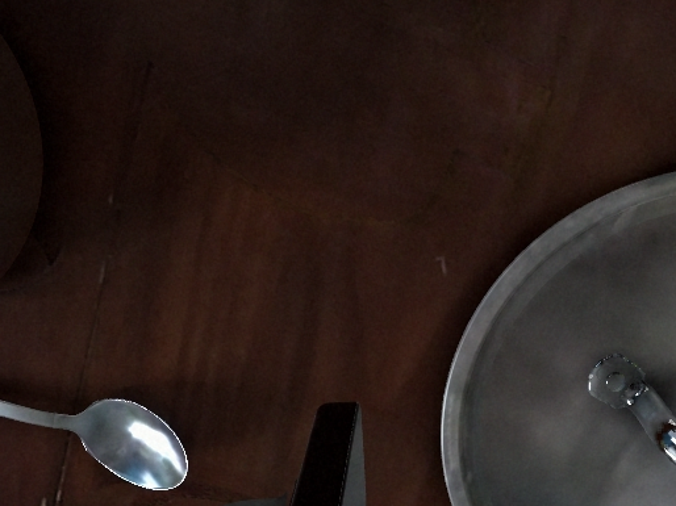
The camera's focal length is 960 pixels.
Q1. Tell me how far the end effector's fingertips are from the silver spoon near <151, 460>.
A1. I'd put it at 22.1 centimeters.

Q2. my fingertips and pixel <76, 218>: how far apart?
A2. Close to 22.3 centimeters.

